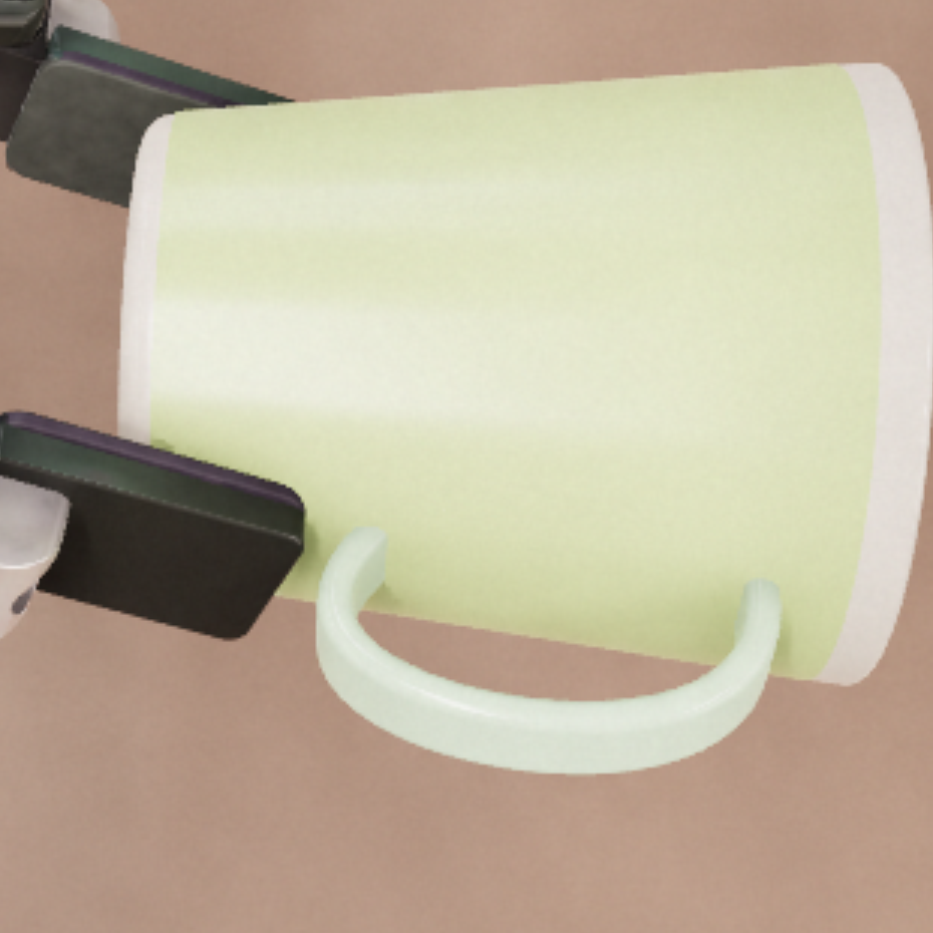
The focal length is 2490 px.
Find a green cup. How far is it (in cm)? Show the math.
Position in the image: (759, 293)
Endpoints: (507, 87), (557, 772)
Size in the image = √((557 − 507)² + (772 − 87)²) = 687 px
Physical size ≈ 8.1 cm
Distance from the camera = focal length × physical size / size in the image = 2490 × 8.1 / 687 = 29.4 cm
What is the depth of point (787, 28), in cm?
59.9
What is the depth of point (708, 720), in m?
0.272
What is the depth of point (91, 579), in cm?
28.9
